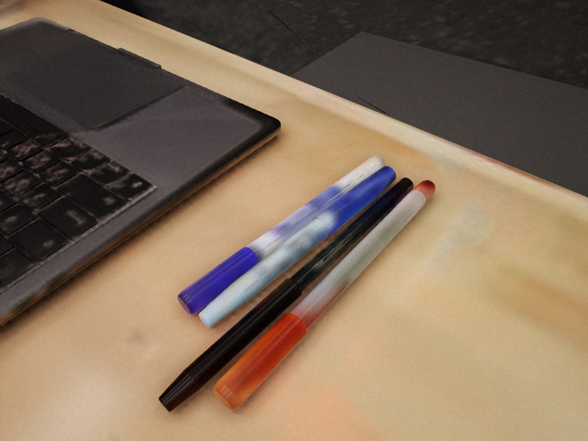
| point (463, 151) camera range | 11 inches |
| the black pen at (331, 253) z-depth | 8 inches |
| closest between point (436, 288) and point (260, 411) | point (260, 411) |
| point (195, 138) or point (40, 223) farther away | point (195, 138) |
| point (105, 107) distance from viewpoint | 12 inches |
